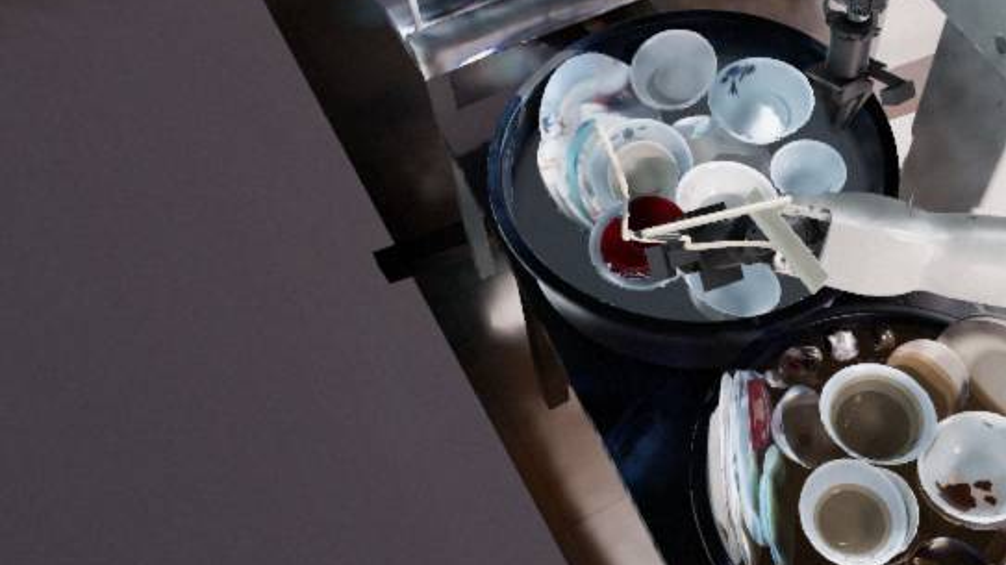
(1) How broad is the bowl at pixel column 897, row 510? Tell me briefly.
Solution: For the bowl at pixel column 897, row 510, the width is 0.5 ft.
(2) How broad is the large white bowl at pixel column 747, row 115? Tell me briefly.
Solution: For the large white bowl at pixel column 747, row 115, the width is 0.5 ft.
